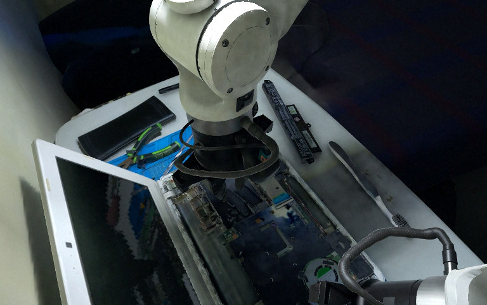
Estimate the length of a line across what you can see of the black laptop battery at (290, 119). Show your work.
Physical span ≈ 4.3 cm
Edges: (280, 125), (300, 115)
Span in pixels = √((300 - 280)² + (125 - 115)²) = 22 px
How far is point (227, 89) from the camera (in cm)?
27.4
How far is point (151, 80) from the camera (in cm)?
108.0
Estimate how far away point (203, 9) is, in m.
0.249
